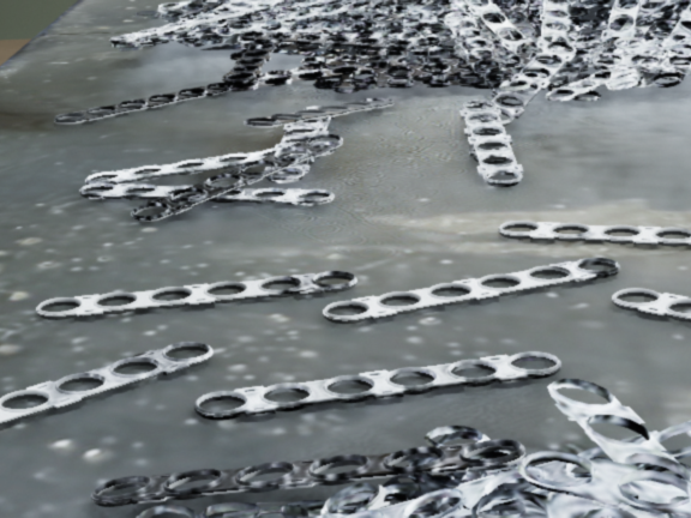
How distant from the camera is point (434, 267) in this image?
61.8 centimetres

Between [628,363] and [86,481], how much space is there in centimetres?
17.6

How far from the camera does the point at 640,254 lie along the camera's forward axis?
24.59 inches

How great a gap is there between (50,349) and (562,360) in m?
0.169

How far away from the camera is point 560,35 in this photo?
3.179 feet

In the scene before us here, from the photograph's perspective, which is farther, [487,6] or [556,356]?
[487,6]

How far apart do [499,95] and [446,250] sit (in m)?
0.216

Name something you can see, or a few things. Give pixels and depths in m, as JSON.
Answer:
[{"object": "strip", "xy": [234, 483], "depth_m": 0.428}]

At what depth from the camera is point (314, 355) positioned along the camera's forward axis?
1.764ft

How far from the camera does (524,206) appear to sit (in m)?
0.691

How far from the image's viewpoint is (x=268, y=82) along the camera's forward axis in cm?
90.4

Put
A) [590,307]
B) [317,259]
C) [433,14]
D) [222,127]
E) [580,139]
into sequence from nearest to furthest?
[590,307], [317,259], [580,139], [222,127], [433,14]

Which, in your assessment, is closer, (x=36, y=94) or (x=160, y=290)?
(x=160, y=290)

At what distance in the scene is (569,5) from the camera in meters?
1.010

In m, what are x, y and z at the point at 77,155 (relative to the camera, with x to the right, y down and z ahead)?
(-0.131, -0.051, 0.803)

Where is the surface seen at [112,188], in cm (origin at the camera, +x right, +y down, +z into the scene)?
(-10.4, -3.1, 73.6)

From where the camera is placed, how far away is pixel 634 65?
88.1 cm

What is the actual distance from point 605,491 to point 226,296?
0.274 metres
